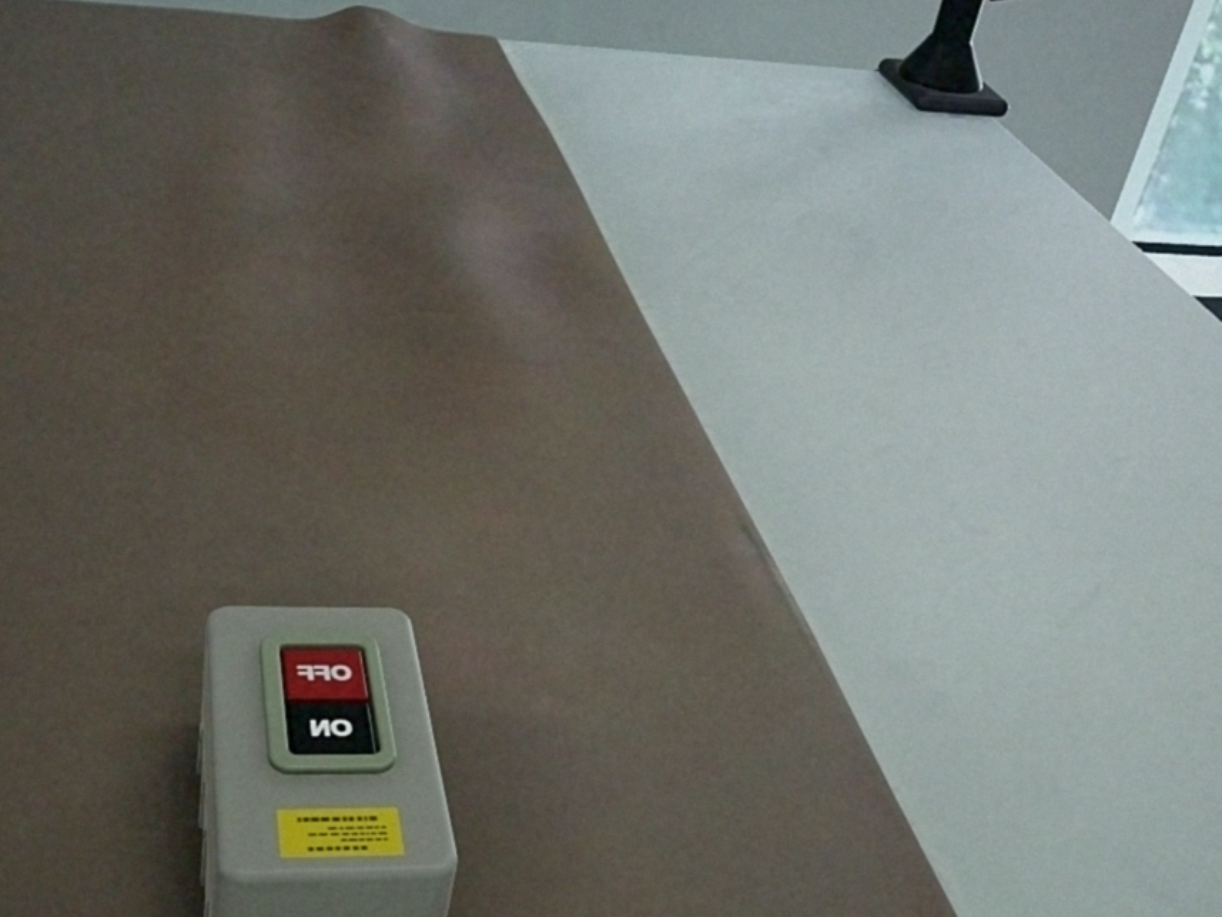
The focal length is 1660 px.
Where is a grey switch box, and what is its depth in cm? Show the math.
Pixel: (341, 810)
Opposite edges: (199, 808), (446, 800)
Size in pixels = sqrt((446 - 199)**2 + (808 - 800)**2) = 247 px
Physical size ~ 6.4 cm
Depth = focal length * physical size / size in pixels = 1660 * 6.4 / 247 = 43.0 cm
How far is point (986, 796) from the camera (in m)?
0.506
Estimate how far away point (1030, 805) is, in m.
0.506
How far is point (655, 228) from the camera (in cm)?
82.6
